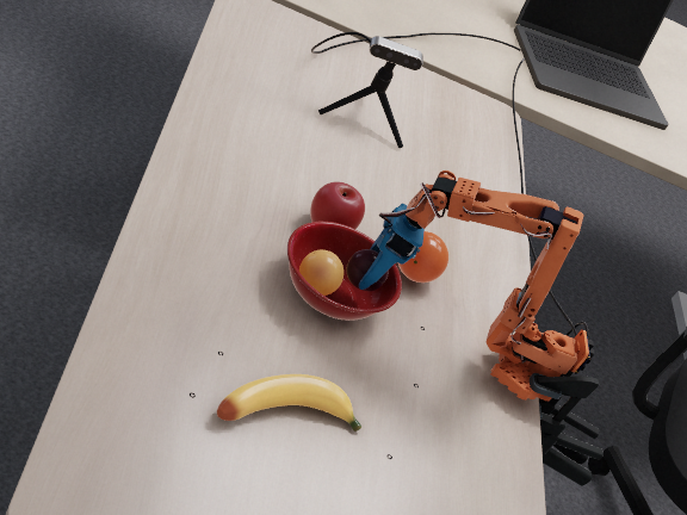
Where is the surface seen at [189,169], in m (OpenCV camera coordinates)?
(-0.217, -0.123, 1.533)

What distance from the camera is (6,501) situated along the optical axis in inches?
74.46

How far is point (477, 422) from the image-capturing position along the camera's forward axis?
1410 millimetres

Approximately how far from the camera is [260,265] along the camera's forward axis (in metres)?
1.452

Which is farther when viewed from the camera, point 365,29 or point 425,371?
point 365,29

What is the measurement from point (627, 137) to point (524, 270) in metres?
0.617

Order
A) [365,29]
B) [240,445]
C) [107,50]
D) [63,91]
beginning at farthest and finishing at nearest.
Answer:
[107,50], [63,91], [365,29], [240,445]

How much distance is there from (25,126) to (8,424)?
879mm

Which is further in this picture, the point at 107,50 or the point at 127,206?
the point at 107,50

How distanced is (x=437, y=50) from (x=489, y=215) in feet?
2.772

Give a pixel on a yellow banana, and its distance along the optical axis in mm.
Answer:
(241, 404), 1225 mm

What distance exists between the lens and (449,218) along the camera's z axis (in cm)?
171.5

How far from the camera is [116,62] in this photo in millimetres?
2946

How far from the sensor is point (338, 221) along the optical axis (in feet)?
4.955

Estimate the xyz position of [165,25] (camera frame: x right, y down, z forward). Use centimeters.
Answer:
(-51.9, -67.6, 317.7)

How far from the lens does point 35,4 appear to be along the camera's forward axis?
298.3cm

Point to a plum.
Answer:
(363, 256)

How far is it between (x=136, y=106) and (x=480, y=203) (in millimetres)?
1691

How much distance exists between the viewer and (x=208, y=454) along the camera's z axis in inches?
47.03
